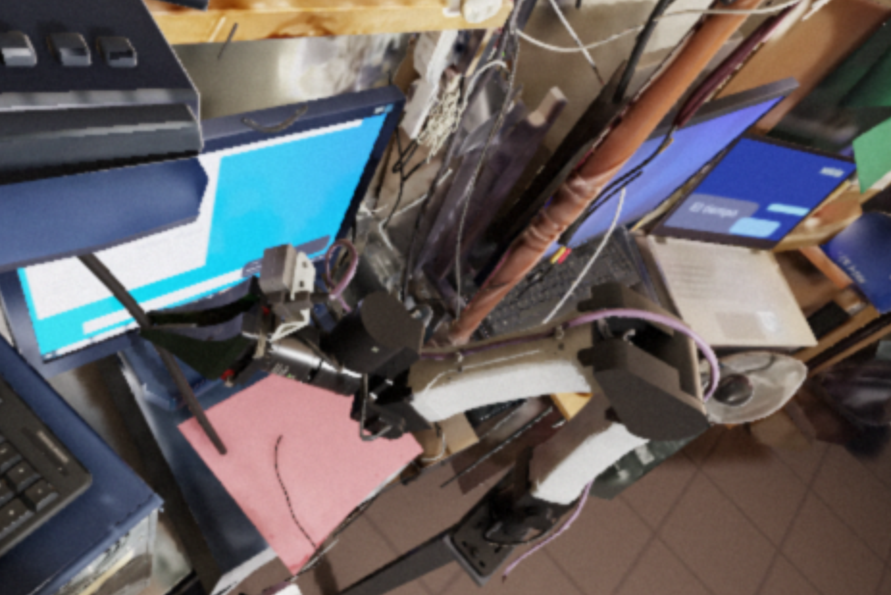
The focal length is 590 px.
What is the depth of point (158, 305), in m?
0.691
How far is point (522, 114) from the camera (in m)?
0.851
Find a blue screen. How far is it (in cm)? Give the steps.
Pixel: (766, 176)
Endpoints: (719, 346), (766, 137)
Apparent size = √((766 - 719)² + (346 - 137)²) = 214 px
True size ≈ 45.0 cm
Depth = focal length · true size / apparent size = 590 · 45.0 / 214 = 124.1 cm
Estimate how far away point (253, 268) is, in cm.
75.0
